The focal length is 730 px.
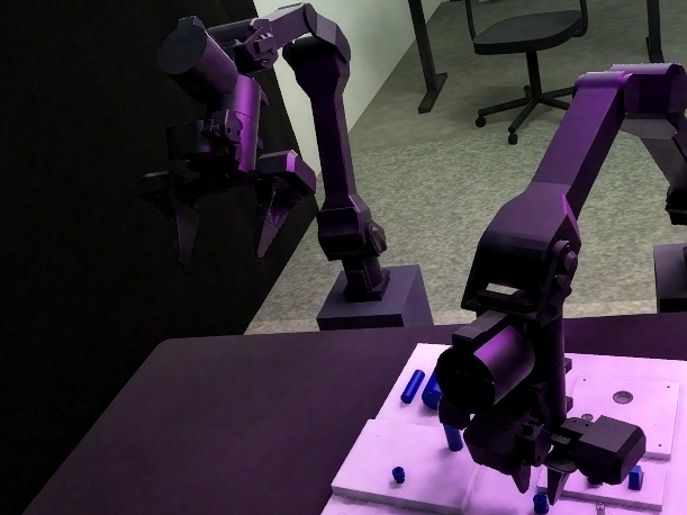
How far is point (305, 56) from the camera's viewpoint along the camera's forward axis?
3.407ft

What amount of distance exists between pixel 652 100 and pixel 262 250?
1.303 ft

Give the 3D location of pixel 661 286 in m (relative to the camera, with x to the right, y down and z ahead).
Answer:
(0.432, 0.039, 0.975)

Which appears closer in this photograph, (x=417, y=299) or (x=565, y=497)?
(x=565, y=497)

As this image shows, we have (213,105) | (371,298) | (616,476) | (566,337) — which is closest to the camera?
(616,476)

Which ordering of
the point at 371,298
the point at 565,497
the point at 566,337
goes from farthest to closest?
the point at 371,298 > the point at 566,337 > the point at 565,497

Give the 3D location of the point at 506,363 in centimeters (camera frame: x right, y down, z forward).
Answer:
(12.6, 8.2, 55.7)

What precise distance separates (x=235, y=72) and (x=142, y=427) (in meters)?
0.522

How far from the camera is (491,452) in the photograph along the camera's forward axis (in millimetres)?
595

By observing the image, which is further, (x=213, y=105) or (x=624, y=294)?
(x=624, y=294)

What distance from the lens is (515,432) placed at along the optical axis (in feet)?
1.967

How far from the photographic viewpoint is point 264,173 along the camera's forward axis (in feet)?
2.361

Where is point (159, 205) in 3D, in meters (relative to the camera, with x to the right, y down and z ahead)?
(-0.194, -0.055, 0.771)

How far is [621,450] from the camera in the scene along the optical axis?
0.589 meters

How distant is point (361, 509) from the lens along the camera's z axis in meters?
0.765

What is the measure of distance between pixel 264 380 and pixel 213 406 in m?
0.079

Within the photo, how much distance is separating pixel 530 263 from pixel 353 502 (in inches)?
14.11

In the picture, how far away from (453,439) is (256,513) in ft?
0.779

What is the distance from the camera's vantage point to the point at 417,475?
768 millimetres

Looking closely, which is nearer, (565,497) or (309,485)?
(565,497)

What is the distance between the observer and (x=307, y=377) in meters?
1.007

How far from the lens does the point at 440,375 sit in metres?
0.580

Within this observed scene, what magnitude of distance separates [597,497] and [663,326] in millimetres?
297
